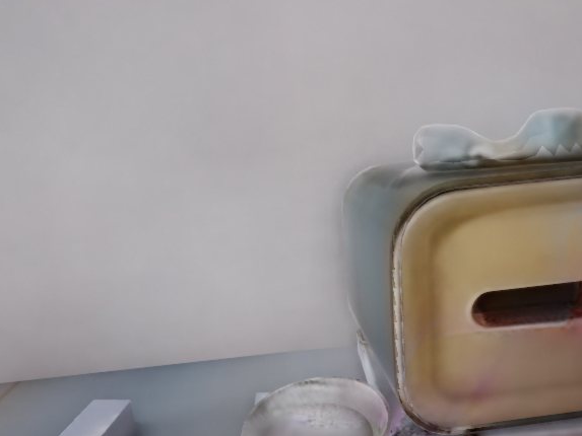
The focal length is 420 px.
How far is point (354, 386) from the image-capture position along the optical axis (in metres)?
0.242

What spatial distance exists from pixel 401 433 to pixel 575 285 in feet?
0.389

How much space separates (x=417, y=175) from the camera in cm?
21.4

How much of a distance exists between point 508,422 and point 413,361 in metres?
0.061

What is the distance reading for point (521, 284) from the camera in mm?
199

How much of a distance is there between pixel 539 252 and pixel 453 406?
8.5cm

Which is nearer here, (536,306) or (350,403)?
(536,306)

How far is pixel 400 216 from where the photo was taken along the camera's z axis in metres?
0.185

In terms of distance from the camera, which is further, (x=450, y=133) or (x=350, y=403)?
(x=350, y=403)

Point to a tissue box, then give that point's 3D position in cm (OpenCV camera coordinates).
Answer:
[364,219], at (4.1, 0.1, 23.6)

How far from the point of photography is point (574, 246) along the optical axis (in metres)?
0.197

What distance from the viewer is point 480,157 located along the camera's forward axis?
19.8 cm

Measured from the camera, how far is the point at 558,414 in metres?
0.211

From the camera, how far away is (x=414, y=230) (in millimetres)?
187

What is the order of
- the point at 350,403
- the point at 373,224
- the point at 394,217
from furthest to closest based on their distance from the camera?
the point at 350,403, the point at 373,224, the point at 394,217

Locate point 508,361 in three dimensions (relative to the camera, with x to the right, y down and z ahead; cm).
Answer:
(10.7, 7.1, 20.6)

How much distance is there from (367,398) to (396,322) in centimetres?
6.7

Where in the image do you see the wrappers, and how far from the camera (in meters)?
[448, 147], 0.198 meters

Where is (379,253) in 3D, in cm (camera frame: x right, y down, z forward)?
(4.4, 1.8, 20.9)
